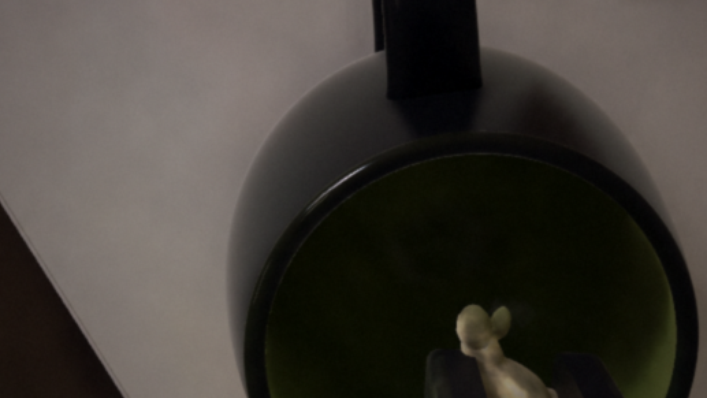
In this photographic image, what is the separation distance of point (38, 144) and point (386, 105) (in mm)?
133

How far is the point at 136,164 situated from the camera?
11.62 inches

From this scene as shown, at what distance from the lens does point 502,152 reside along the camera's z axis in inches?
7.22

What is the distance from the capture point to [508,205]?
0.948ft

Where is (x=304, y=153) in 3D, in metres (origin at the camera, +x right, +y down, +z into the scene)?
(-0.010, -0.009, 0.203)

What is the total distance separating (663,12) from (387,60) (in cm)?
12.2

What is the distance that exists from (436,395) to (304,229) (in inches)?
1.92

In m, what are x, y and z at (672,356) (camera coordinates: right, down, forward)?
(0.063, 0.031, 0.201)

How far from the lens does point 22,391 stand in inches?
44.33

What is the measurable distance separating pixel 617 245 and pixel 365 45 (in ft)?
0.291

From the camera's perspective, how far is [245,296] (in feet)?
0.639

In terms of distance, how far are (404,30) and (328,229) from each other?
3.97 inches

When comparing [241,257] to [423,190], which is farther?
[423,190]

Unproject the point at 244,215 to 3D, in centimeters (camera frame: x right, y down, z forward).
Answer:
(-2.3, 0.3, 21.6)

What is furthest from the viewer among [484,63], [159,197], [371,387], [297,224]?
[159,197]

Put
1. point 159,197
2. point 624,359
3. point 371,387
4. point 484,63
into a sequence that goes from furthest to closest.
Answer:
point 159,197 > point 371,387 > point 624,359 > point 484,63

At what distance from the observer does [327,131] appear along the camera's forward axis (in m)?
0.204

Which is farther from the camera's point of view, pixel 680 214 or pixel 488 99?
pixel 680 214

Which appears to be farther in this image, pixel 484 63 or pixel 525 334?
pixel 525 334

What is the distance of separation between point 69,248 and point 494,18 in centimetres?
14.0

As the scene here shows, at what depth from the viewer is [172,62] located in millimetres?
288

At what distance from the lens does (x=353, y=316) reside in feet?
0.943

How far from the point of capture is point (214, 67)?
288 mm
